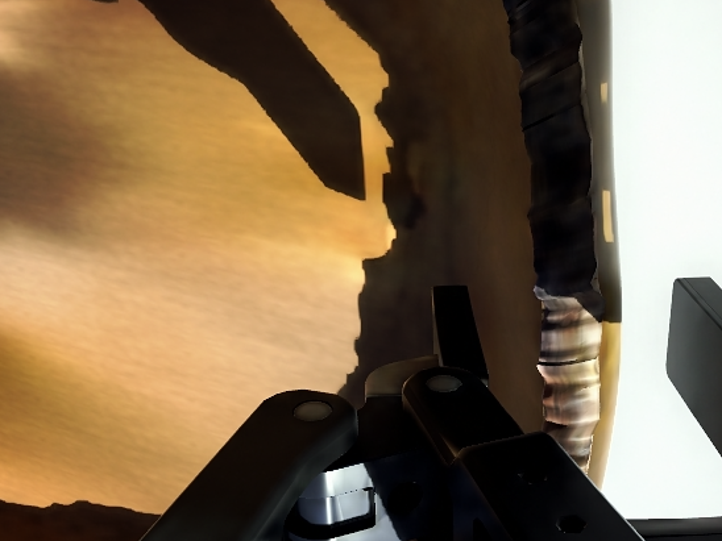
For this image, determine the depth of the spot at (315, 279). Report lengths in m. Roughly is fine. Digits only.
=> 0.21
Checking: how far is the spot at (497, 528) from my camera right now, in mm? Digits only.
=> 89
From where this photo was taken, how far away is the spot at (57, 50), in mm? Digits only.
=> 225
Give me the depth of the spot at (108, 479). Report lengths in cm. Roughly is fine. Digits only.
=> 27
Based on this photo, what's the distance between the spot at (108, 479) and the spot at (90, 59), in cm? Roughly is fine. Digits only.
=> 13
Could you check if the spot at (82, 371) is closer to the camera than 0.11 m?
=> no
